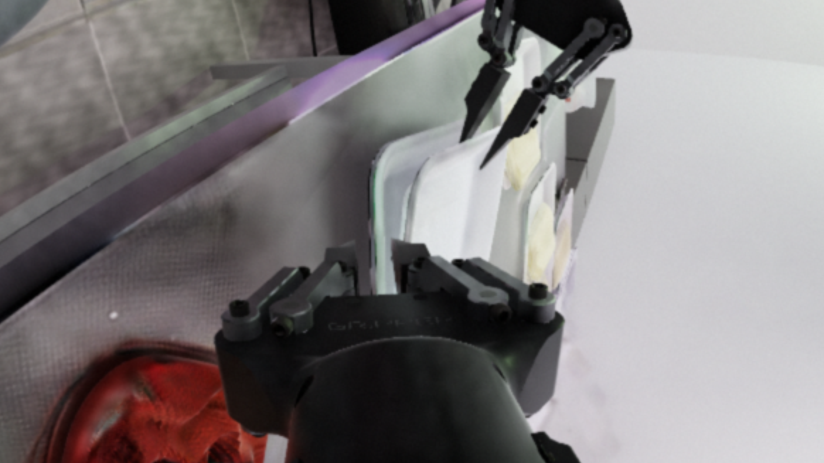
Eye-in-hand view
Robot: what's my move to the cheese portion @ (538, 249) in my own frame, on all axes? [centimetres] Reply in plain English.
24 cm to the right, 13 cm down and 35 cm forward in the hand's frame.
Gripper needs to face the point at (381, 82). What's the shift across and up/down? [centimetres] Reply in plain English.
Correction is 1 cm to the right and 8 cm up.
How far are the pincers' tips from the point at (343, 215)? [centimetres] Reply in plain English.
Looks like 4 cm.
How far to go forward till I'm level with the point at (381, 82)? [centimetres] Reply in plain English.
About 6 cm along the axis.
Does the point at (494, 163) lie closer than 20 cm to the tips of the claw?
Yes.
